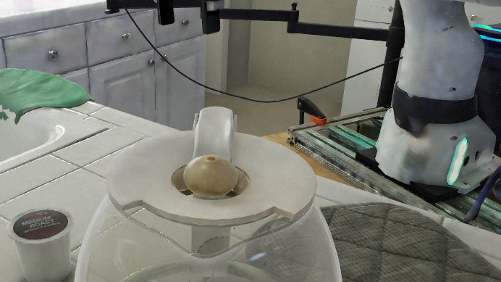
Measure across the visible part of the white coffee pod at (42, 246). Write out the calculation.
Real size ≈ 4.0 cm
Edges: (15, 246), (70, 246)
Apparent size = 70 - 15 = 55 px
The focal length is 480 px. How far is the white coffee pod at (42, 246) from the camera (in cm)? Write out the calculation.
Depth = focal length · real size / apparent size = 480 · 4.0 / 55 = 34.9 cm
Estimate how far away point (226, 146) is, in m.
0.27
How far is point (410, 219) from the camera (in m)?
0.44
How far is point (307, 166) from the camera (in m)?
0.25
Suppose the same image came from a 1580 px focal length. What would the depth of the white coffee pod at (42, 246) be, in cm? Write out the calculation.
Depth = focal length · real size / apparent size = 1580 · 4.0 / 55 = 114.9 cm
